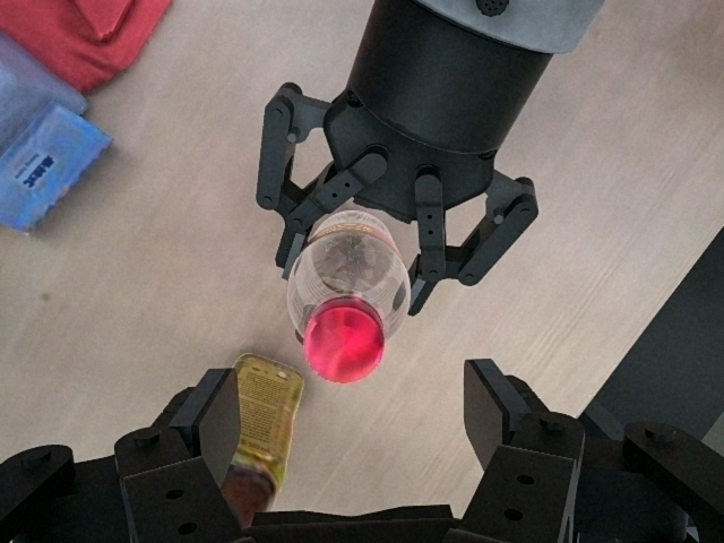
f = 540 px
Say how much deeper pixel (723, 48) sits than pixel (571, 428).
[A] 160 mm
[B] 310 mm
[B] 310 mm
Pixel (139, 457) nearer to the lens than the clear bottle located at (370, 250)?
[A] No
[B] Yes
[B] Yes
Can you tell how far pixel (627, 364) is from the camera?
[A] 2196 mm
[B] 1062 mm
[B] 1062 mm
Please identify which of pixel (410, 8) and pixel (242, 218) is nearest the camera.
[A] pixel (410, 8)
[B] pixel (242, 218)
[A] pixel (410, 8)
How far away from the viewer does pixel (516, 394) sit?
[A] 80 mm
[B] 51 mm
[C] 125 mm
[C] 125 mm
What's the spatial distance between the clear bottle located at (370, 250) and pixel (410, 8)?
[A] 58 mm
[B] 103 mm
[B] 103 mm
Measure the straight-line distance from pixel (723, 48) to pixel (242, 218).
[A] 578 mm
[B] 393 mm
[B] 393 mm
